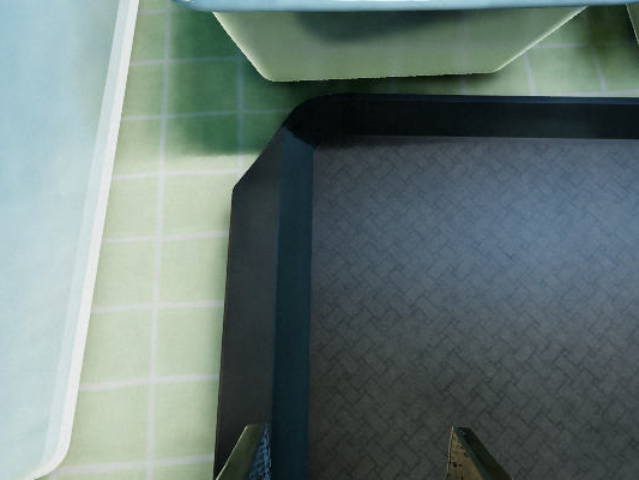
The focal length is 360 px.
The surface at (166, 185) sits 0.223 metres from the camera.
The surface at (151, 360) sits 0.201 metres from the camera.
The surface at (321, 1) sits 0.140 metres from the camera.
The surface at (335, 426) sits 0.190 metres from the camera.
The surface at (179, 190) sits 0.222 metres from the camera.
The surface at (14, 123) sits 0.149 metres from the camera.
